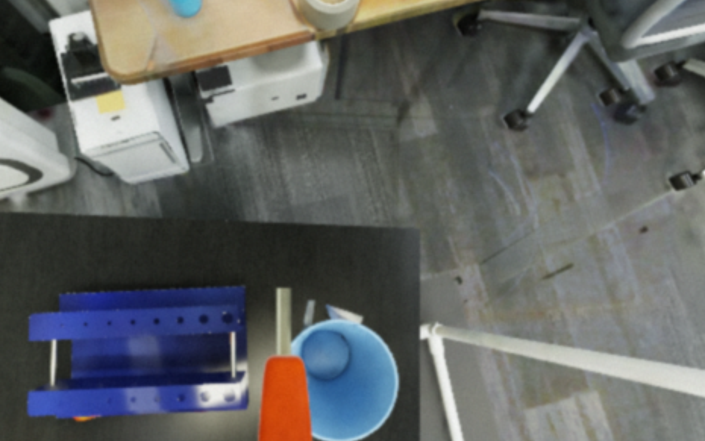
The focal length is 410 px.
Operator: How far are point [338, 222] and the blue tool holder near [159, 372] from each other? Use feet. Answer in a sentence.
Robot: From point [338, 222] to the blue tool holder near [159, 372] it is 3.5 ft.
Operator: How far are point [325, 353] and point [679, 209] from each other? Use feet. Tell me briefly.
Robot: From point [325, 353] to point [679, 209] it is 5.5 ft.
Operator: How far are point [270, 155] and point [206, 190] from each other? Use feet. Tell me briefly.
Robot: From point [270, 155] to point [206, 190] it is 0.8 ft.
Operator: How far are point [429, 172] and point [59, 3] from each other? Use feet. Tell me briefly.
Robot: From point [429, 172] to point [59, 3] it is 4.6 ft.
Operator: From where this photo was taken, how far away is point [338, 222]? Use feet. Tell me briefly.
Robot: The depth at point [338, 222] is 4.7 ft.
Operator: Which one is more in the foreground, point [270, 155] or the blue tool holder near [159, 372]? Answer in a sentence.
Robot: Point [270, 155] and the blue tool holder near [159, 372] differ in depth, and the closer of them is the blue tool holder near [159, 372].
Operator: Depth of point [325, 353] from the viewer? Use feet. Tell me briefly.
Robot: Point [325, 353] is at a depth of 1.4 ft.
